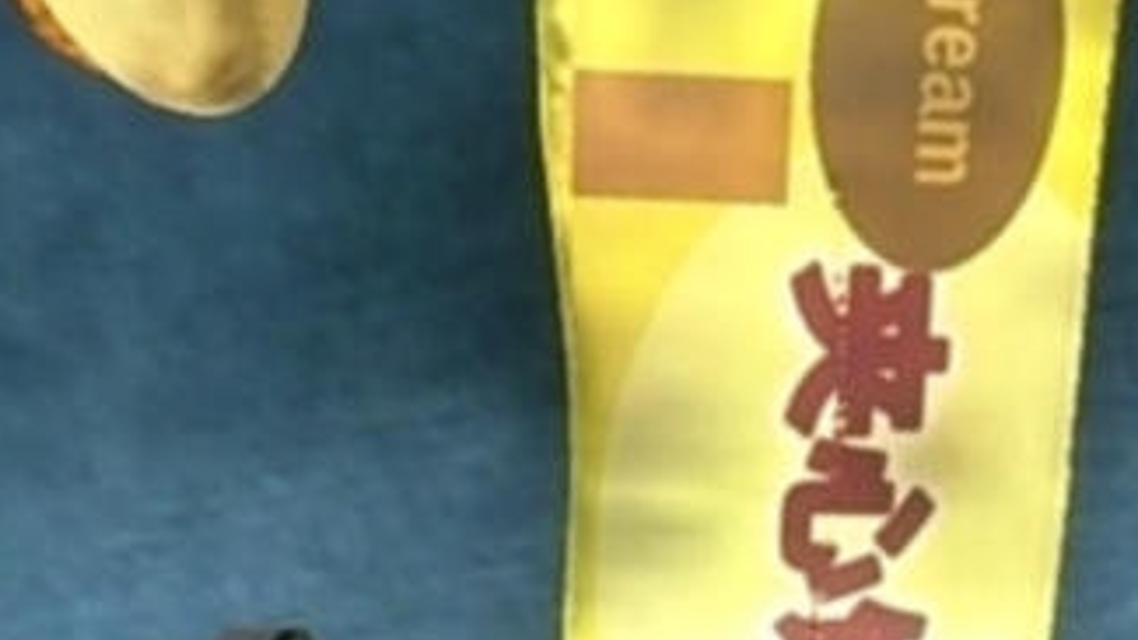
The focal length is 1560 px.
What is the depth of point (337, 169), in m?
0.20
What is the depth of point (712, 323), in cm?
15.5
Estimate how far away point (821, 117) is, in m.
0.15
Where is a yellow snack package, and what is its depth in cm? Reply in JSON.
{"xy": [782, 575], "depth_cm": 16.4}
